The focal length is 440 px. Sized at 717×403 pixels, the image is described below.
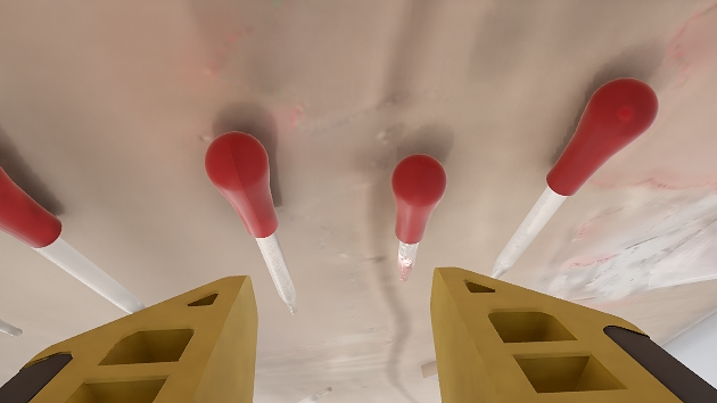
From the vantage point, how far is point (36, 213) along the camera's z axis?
0.120 meters

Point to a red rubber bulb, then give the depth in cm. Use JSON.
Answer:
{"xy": [411, 175], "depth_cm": 11.7}

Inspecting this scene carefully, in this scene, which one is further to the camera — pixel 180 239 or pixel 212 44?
pixel 180 239

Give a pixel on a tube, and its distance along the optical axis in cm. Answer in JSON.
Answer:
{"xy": [536, 220], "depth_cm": 15.2}

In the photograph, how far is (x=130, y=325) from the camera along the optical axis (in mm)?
70

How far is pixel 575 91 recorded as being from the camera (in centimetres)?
11.6

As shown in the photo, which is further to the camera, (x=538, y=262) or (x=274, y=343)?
(x=274, y=343)

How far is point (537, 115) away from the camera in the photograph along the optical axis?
122 millimetres

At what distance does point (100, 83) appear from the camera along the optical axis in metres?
0.097

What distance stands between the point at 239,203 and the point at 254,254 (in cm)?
5.3

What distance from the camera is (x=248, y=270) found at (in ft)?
0.573

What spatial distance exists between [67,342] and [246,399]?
0.032 metres

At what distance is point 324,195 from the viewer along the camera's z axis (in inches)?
5.52

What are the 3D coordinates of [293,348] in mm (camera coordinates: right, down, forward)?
(-38, 86, 259)

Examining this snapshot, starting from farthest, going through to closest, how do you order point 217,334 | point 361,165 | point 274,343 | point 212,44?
1. point 274,343
2. point 361,165
3. point 212,44
4. point 217,334

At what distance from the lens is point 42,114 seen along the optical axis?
0.334 feet

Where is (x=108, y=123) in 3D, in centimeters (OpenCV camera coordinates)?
(-6.0, -1.9, 10.6)

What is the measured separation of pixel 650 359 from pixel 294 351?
229 mm

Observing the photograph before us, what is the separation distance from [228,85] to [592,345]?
8.7cm
